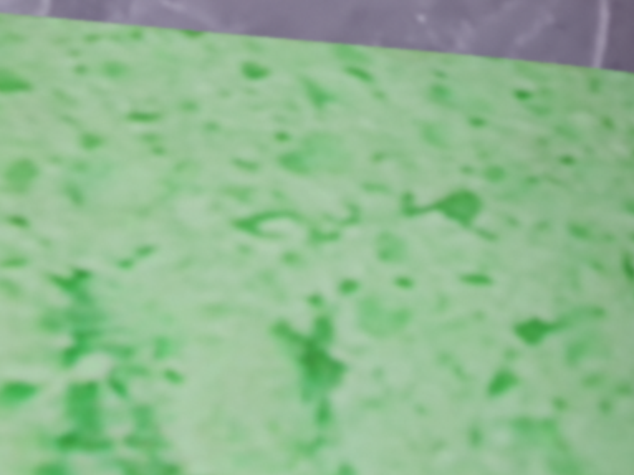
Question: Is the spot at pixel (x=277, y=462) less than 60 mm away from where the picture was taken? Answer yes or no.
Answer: No

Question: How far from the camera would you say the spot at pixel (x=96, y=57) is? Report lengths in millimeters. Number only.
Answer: 118

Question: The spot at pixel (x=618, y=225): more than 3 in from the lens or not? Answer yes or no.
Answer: Yes

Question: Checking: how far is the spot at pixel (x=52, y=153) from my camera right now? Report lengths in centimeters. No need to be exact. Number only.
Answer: 11

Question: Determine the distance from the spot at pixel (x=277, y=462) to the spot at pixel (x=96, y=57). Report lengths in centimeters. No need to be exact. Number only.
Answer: 4

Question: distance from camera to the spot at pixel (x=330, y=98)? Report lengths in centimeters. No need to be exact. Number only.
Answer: 12

